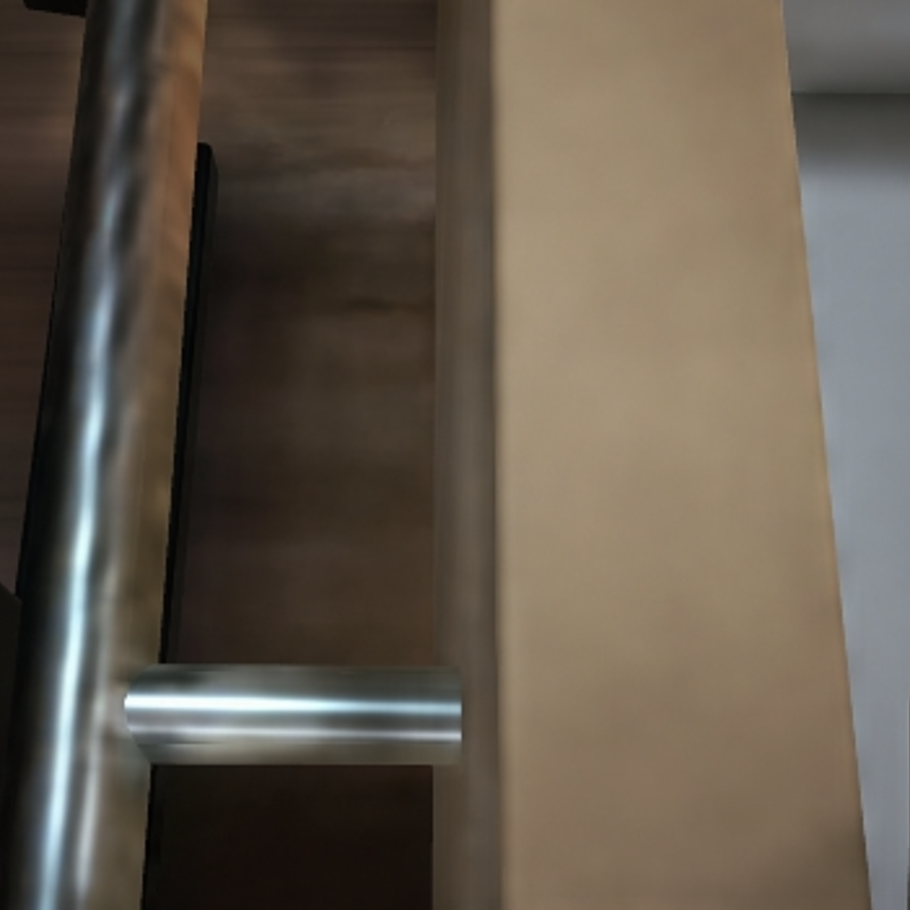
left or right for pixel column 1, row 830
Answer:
Left.
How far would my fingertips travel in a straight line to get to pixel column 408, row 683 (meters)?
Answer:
About 0.034 m.
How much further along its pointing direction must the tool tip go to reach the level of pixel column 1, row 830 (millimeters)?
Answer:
About 28 mm.
